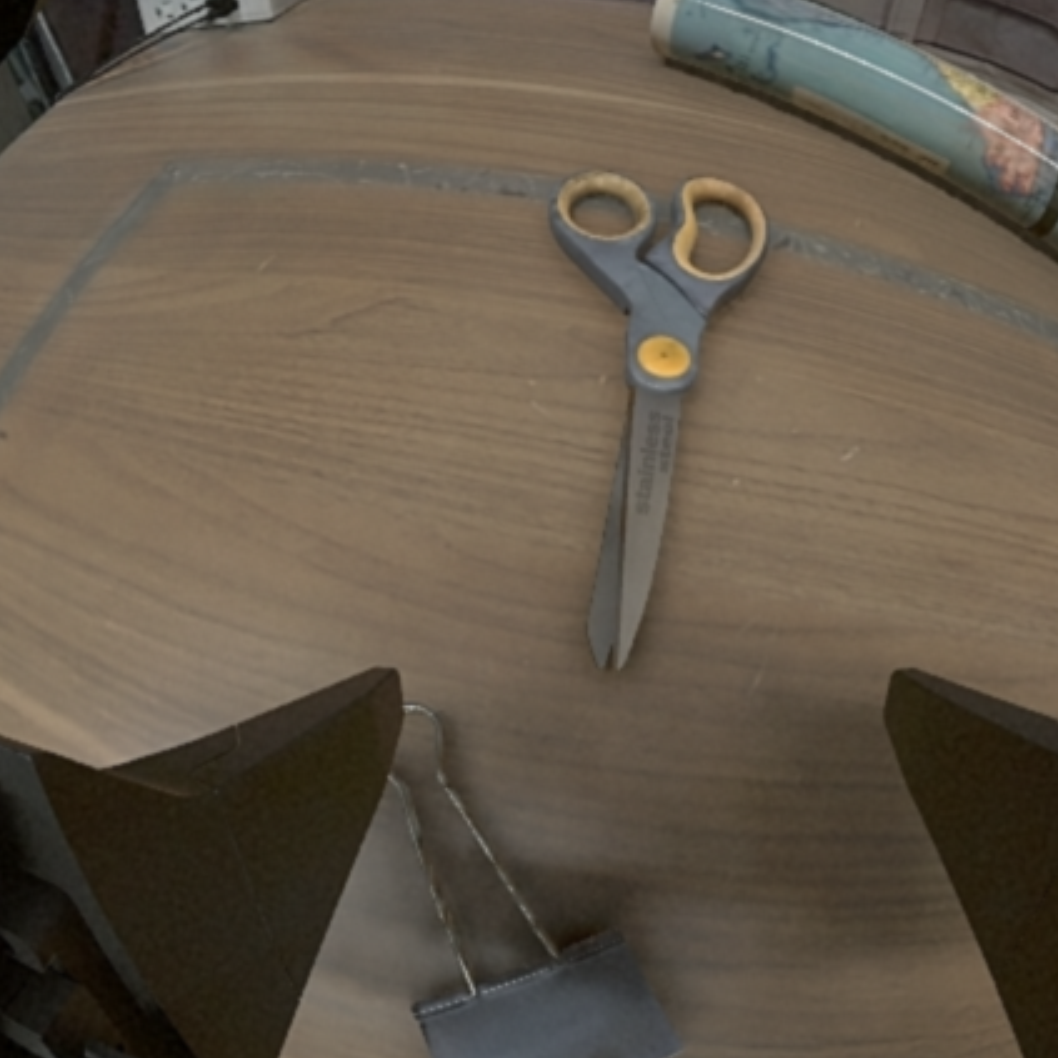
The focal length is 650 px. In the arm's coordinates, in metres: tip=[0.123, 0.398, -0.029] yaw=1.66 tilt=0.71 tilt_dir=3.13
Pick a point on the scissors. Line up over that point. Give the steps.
Scissors: pixel (656, 396)
Going straight down, the gripper lands at: (615, 741)
Error right in the image: about 0.011 m
Error up in the image: about 0.097 m
Image right, in the arm's axes = (cos(yaw), sin(yaw)) = (cos(1.66), sin(1.66)) = (-0.089, 0.996)
Image up, in the arm's axes = (-sin(yaw), cos(yaw)) = (-0.996, -0.089)
Move = error right * image right + error up * image up = 0.011 * (-0.089, 0.996) + 0.097 * (-0.996, -0.089) = (-0.098, 0.002) m
Target = tip + move = (0.123, 0.398) + (-0.098, 0.002) = (0.025, 0.400) m
Length of the move = sqrt((-0.098)^2 + 0.002^2) = 0.098 m
Lined up already (within 0.02 m)? 0.098 >= 0.02, so no
